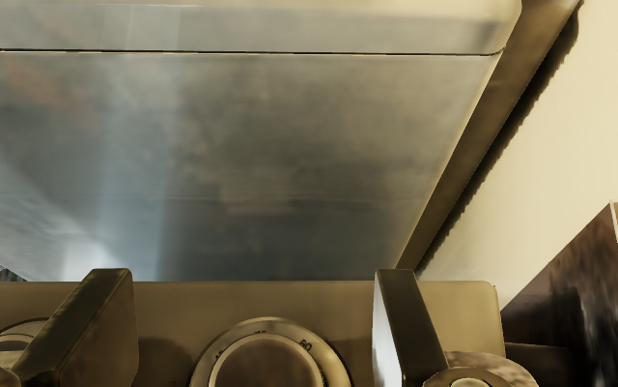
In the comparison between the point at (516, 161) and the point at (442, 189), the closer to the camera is the point at (516, 161).
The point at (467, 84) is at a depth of 0.22 meters.
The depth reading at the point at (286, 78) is 0.22 meters.
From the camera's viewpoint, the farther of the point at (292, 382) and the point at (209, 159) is the point at (209, 159).
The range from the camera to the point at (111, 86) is 0.23 meters.
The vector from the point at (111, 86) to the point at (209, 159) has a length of 0.07 meters.
